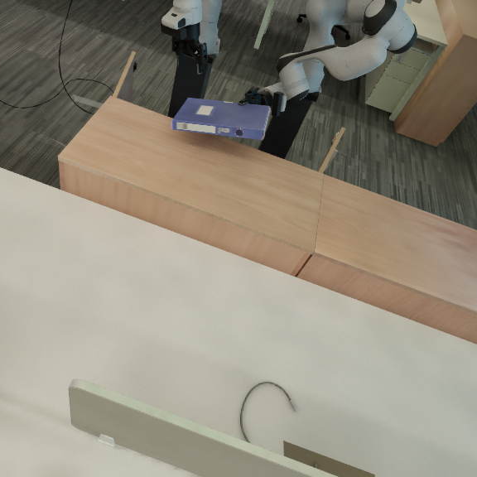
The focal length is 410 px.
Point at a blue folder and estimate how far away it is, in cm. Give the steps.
Location: (218, 117)
Edges: (177, 112), (267, 123)
Apparent span = sqrt((267 - 177)**2 + (123 - 112)**2) = 91 px
True span ~ 32.4 cm
Depth = focal length * true span / apparent span = 410 * 32.4 / 91 = 146.0 cm
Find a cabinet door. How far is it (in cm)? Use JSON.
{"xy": [125, 85], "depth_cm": 181.2}
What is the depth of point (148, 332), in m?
1.197
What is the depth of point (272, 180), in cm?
150.9
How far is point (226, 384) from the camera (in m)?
1.150
